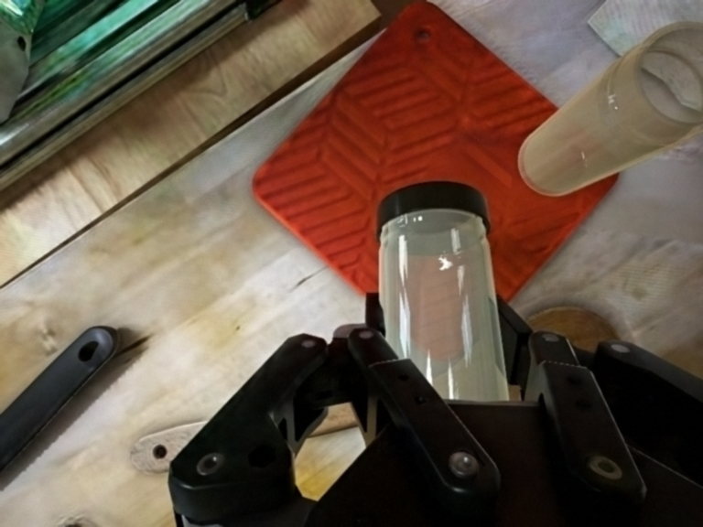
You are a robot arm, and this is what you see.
the glass seen at 622,101 depth estimate (mm) = 149
camera depth of the black handled spatula seen at 27,406 (mm) = 230
the spot at 27,168 observed depth (mm) = 301
distance from camera to the spot at 100,348 (mm) = 229
